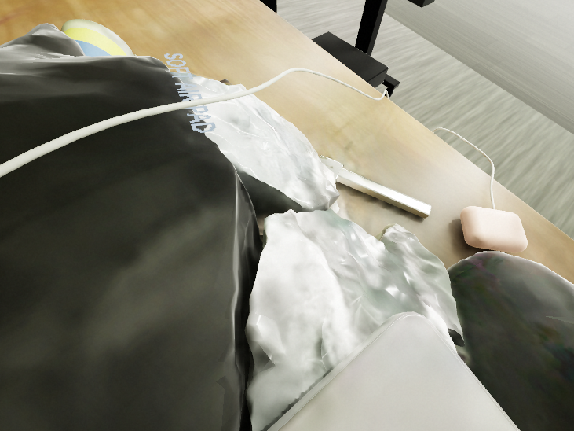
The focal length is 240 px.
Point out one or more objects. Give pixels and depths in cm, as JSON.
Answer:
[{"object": "pink rounded block", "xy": [506, 237], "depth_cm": 20.7}]

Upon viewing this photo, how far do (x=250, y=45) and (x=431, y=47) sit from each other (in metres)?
2.082

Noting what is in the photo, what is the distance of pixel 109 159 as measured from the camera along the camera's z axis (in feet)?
0.396

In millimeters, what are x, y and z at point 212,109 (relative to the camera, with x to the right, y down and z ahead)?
(-51, -76, 176)

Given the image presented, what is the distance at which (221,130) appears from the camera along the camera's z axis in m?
0.161

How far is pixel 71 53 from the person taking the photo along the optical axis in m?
0.222

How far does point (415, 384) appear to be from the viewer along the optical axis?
0.256 ft

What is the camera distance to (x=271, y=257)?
126 mm

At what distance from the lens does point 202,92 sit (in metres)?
0.189

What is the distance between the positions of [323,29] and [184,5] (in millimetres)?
1766

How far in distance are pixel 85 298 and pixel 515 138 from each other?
1.963m

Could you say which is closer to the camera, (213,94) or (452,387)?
(452,387)

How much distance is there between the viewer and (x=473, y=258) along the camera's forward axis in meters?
0.180

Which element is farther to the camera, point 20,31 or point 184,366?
point 20,31

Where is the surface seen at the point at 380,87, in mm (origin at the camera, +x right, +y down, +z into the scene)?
(624, -836, 1464)

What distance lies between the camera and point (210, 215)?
119 mm

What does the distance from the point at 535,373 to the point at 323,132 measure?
28.6 cm
